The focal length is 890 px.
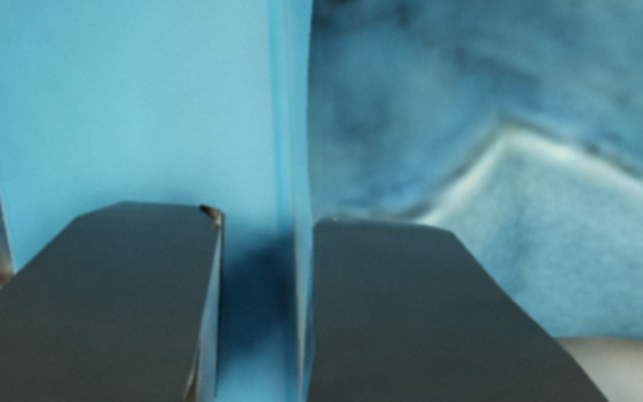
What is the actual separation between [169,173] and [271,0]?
18 millimetres

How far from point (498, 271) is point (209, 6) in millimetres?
63

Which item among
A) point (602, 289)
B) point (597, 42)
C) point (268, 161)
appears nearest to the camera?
point (268, 161)

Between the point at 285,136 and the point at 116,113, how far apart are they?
0.049 ft

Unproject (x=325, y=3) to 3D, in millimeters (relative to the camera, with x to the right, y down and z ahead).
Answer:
(0, -22, 99)

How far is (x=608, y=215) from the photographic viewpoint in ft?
0.371

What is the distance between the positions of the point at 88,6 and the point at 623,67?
0.195 feet

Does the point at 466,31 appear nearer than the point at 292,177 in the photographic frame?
No

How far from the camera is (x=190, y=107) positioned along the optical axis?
7.5cm

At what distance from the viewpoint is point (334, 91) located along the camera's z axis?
10.2 centimetres

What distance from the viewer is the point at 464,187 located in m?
0.109

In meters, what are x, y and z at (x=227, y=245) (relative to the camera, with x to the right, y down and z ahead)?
(-0.008, 0.004, 0.080)

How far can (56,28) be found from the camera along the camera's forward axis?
0.073 m

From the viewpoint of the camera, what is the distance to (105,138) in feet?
0.254

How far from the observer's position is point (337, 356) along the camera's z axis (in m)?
0.051

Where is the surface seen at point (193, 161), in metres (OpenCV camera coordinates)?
(-0.011, -0.003, 0.077)

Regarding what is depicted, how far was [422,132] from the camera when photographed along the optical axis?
105 mm

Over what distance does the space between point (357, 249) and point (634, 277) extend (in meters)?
0.064

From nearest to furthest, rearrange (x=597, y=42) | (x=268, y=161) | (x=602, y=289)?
(x=268, y=161), (x=597, y=42), (x=602, y=289)

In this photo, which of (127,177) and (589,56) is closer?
(127,177)

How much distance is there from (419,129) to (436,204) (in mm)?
10

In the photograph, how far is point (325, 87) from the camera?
0.102 meters

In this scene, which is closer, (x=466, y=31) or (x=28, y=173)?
(x=28, y=173)
